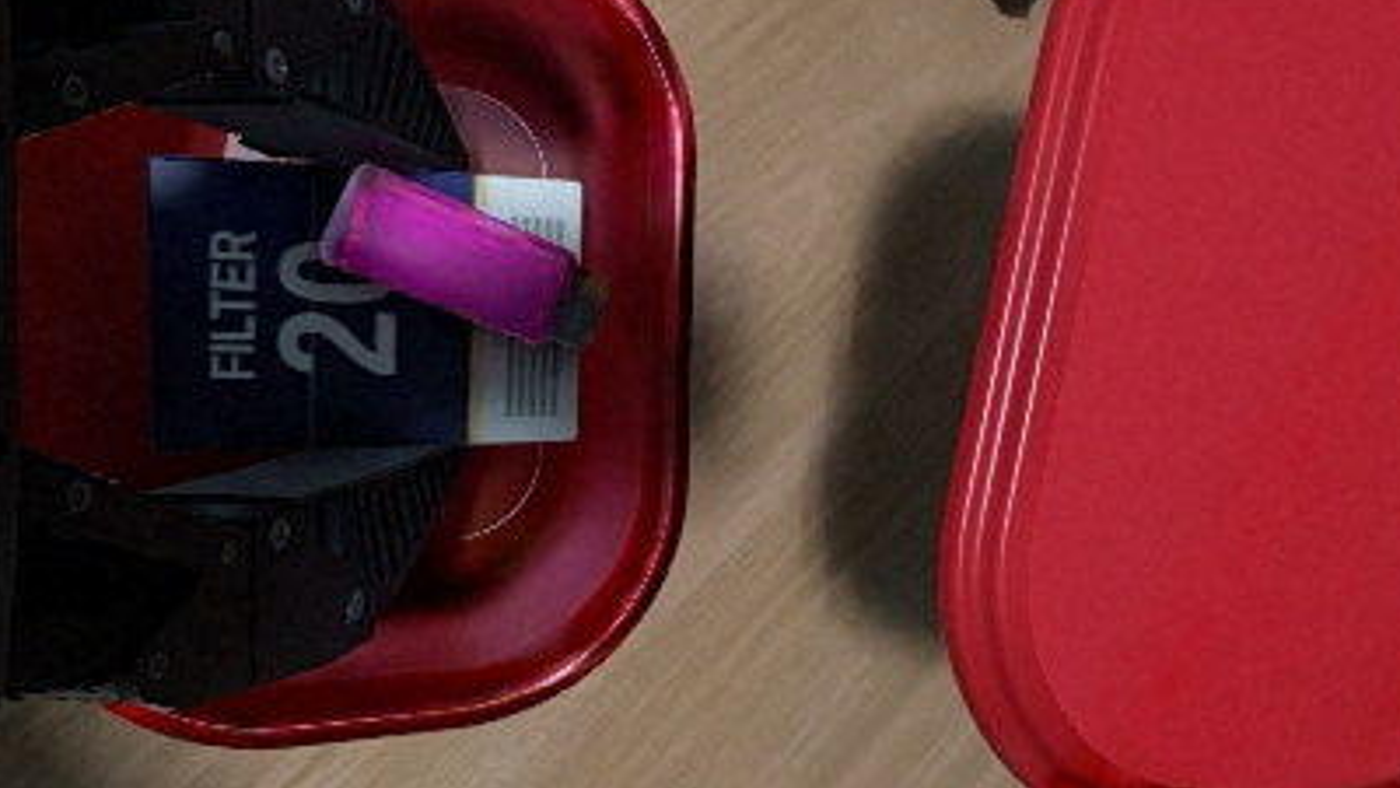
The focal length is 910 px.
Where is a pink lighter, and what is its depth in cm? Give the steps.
Pixel: (456, 278)
Edges: (336, 208), (601, 313)
Apparent size = √((601 − 336)² + (313 − 208)²) = 285 px
Physical size ≈ 5.5 cm
Distance = focal length × physical size ÷ apparent size = 910 × 5.5 ÷ 285 = 17.6 cm
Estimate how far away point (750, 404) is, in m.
0.255
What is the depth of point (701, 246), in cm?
24.9
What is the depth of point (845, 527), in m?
0.266
